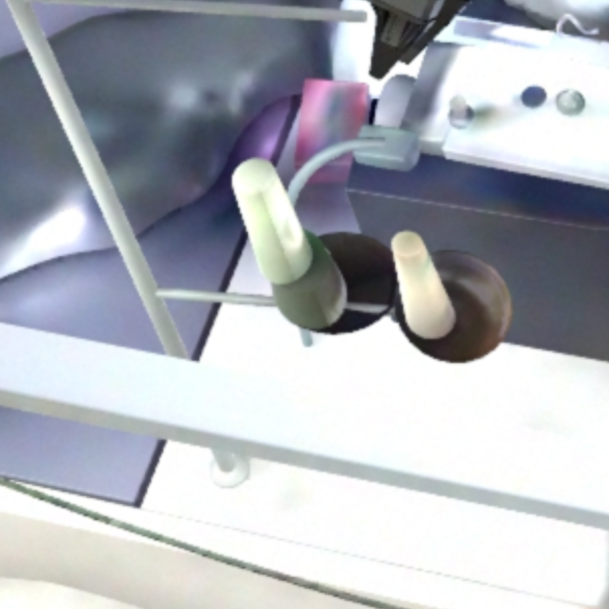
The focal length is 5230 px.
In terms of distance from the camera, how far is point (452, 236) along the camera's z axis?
14.007 feet

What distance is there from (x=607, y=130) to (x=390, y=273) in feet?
0.787

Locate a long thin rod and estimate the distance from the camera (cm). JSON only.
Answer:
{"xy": [158, 311], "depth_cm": 416.7}

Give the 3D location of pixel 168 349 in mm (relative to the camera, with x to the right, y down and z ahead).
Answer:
(-110, 37, 4218)

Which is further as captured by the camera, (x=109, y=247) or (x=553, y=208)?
(x=109, y=247)

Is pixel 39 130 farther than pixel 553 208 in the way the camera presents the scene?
Yes

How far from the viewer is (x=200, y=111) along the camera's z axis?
4549mm

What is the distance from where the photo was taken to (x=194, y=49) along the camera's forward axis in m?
4.581

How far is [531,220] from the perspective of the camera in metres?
4.208

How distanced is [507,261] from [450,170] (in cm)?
8.9

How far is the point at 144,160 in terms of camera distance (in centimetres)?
453.0

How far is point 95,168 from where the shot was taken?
3.989 m

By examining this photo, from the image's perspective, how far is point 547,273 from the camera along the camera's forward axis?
4.273 m

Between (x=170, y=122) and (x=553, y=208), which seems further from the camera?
(x=170, y=122)

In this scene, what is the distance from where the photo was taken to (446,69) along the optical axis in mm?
4306

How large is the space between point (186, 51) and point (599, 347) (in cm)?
49.0

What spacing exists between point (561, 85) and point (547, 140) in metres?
0.055

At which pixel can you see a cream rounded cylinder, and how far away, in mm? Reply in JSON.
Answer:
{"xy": [410, 261], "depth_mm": 3975}

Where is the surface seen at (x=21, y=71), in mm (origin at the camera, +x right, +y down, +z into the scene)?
(-249, -205, 4606)
